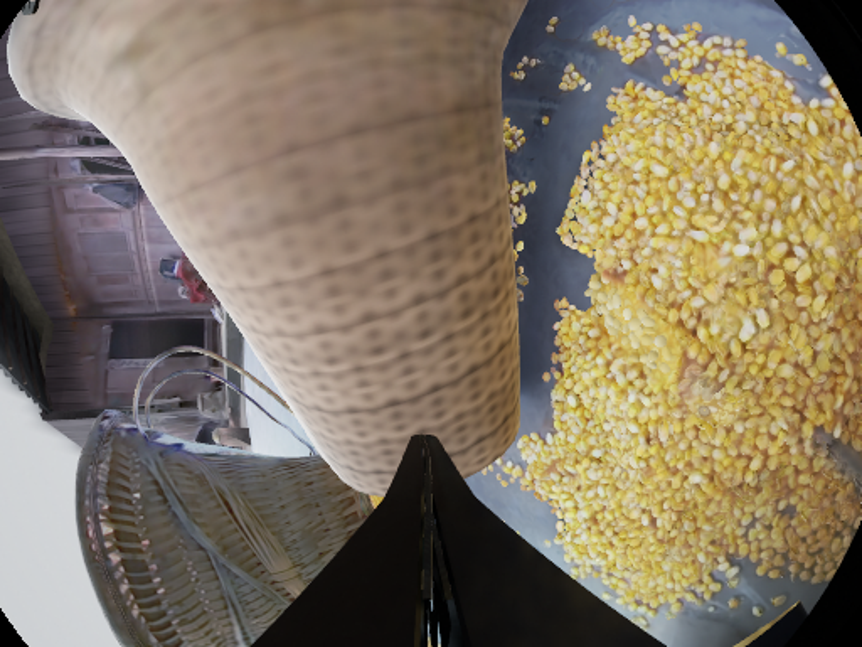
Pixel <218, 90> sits 0.144 m from the camera.
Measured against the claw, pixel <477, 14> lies right.
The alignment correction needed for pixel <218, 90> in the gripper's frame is 0.109 m left and 0.132 m up.
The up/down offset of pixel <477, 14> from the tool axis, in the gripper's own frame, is 0.196 m up.
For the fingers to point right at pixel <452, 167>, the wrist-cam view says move up.
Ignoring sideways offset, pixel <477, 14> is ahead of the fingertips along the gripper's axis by 0.184 m.
